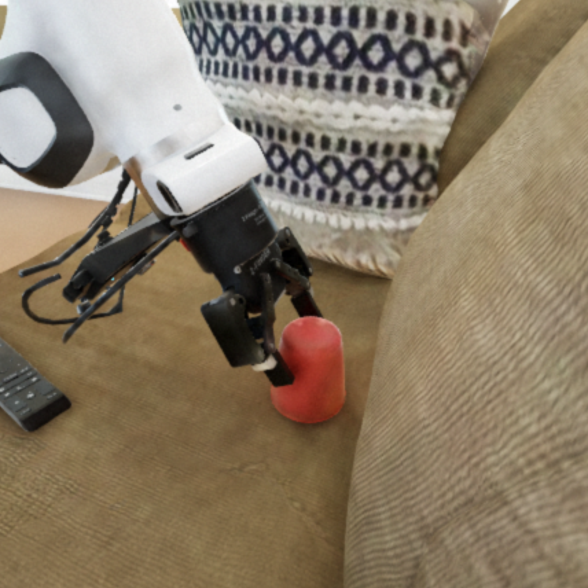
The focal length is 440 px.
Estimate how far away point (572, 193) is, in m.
0.171
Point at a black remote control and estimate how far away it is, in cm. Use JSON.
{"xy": [19, 375], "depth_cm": 43.2}
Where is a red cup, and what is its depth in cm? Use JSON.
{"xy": [311, 362], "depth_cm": 39.0}
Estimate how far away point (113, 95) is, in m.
0.282
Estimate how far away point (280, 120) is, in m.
0.585
